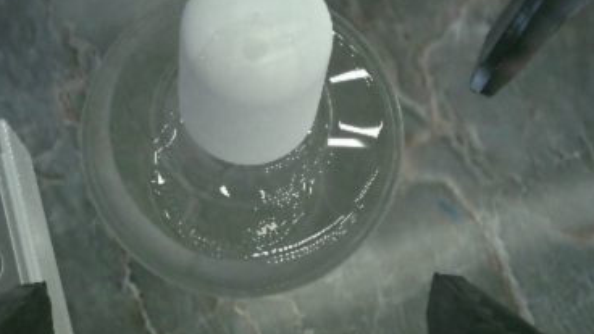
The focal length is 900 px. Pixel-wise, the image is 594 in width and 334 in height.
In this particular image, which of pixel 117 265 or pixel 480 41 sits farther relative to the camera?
pixel 480 41

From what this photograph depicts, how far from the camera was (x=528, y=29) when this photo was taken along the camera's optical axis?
0.167 meters

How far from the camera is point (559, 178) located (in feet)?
0.866

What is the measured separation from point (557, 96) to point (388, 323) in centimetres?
8.6

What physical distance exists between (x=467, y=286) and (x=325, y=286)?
0.112 meters

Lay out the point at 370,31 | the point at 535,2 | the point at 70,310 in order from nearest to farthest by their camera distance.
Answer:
the point at 535,2 < the point at 70,310 < the point at 370,31

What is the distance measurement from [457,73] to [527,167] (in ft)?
0.112

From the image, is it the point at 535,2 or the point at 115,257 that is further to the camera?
the point at 115,257

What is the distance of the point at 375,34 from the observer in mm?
270

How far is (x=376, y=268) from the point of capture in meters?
0.252

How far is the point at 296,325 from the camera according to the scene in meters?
0.246

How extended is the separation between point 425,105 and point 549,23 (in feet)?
0.333

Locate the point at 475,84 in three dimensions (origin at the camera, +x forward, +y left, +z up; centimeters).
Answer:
(17.8, -3.5, 1.6)

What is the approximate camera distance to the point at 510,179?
262 mm

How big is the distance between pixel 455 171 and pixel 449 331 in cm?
12.9

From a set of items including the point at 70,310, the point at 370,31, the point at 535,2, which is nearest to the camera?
the point at 535,2

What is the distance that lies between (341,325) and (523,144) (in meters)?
0.076

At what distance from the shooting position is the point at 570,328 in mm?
253

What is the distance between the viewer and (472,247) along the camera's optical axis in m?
0.256

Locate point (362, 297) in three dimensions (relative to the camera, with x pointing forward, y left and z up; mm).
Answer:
(250, -18, -36)

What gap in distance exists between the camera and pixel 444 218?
25.8cm

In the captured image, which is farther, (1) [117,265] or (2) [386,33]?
(2) [386,33]

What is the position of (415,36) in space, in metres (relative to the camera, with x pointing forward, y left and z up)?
(0.271, -0.036, 0.039)
